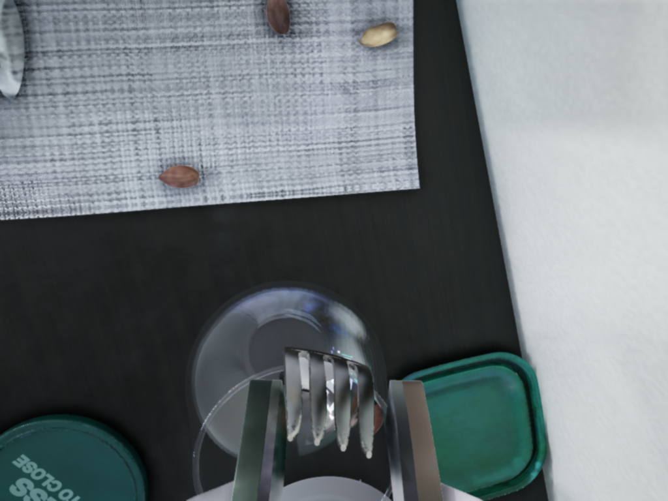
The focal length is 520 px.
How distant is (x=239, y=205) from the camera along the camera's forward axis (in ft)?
0.860

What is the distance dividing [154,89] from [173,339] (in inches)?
4.90

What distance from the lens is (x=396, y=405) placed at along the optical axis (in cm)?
11.2

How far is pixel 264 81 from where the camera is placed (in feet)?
0.832

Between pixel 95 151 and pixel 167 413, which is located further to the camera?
pixel 167 413

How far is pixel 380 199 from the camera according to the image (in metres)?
0.272

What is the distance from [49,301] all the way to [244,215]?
10.5cm

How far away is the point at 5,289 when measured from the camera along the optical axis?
0.253 meters

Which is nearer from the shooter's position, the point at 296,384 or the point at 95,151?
the point at 296,384

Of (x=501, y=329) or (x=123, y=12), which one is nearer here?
(x=123, y=12)

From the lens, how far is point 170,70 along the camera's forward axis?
0.247 m

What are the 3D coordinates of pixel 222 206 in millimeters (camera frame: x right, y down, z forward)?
(-56, -22, 261)

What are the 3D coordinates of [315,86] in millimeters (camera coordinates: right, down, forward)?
(-9, -81, 257)

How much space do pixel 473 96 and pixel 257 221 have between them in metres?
0.130

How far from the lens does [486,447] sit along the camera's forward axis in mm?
302

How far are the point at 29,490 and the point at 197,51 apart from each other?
0.769ft

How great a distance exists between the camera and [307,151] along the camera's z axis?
0.261 m
